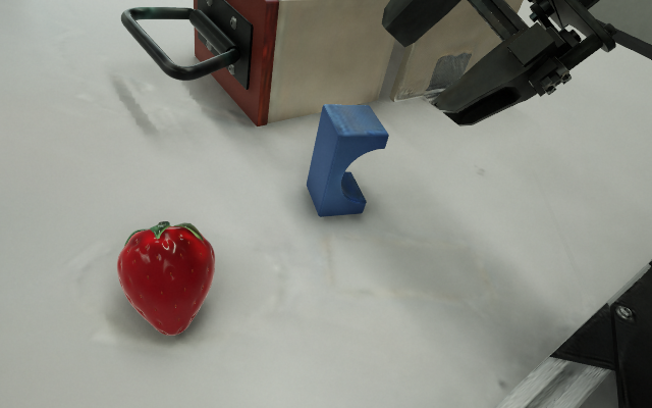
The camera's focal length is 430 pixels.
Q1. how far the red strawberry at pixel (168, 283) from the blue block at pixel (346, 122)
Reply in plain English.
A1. Estimated: 11.8 centimetres.

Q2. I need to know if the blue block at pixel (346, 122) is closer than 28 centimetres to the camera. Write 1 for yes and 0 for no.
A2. 1

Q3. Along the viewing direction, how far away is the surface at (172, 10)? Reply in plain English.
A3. I'd say 31.9 centimetres.

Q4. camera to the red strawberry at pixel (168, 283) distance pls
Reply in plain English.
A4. Roughly 16.8 centimetres.

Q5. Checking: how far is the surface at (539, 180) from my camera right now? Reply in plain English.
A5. That's 33.3 centimetres.

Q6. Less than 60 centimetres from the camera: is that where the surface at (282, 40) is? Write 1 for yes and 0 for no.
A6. 1

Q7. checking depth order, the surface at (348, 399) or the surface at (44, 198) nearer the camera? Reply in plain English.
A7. That's the surface at (348, 399).

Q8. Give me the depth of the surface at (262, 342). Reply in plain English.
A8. Approximately 19.1 centimetres.

